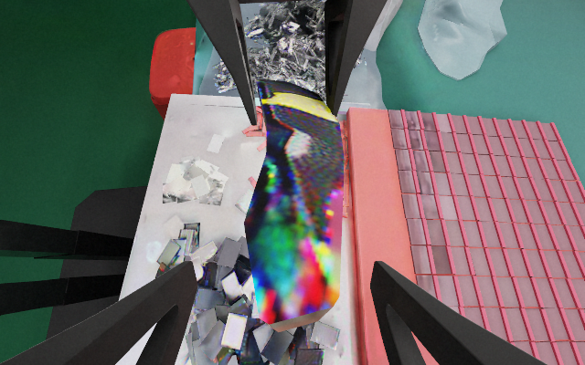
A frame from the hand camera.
What planar move lines the claw up with the white shallow tray at 182,115, no forward motion (centimetres)?

left: 16.1 cm and up: 2.3 cm

What planar move lines the claw up with the spot at pixel 382,84, no forward motion (centimetres)?

right: 15.6 cm and up: 6.6 cm

From the tips of the fingers, how far forward along the approach axis is the off-white thin chips at 180,189 (centimetres)?

20.1 cm

